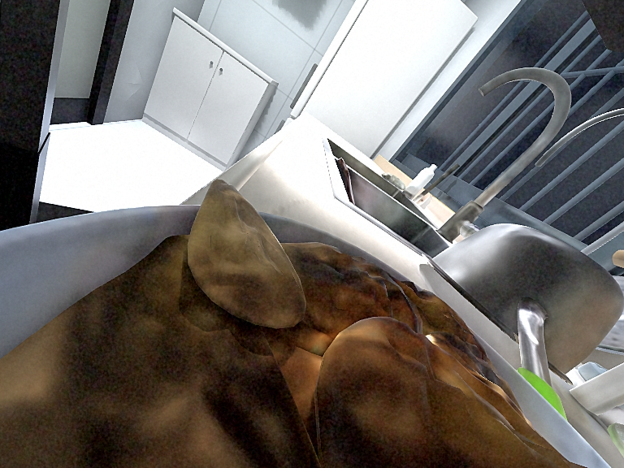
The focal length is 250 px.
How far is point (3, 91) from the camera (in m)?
0.324
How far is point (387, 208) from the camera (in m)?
0.642
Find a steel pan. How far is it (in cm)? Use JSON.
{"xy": [580, 302], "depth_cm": 19.1}
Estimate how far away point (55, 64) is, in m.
0.354
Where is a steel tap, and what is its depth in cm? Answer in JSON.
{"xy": [455, 224], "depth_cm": 60.8}
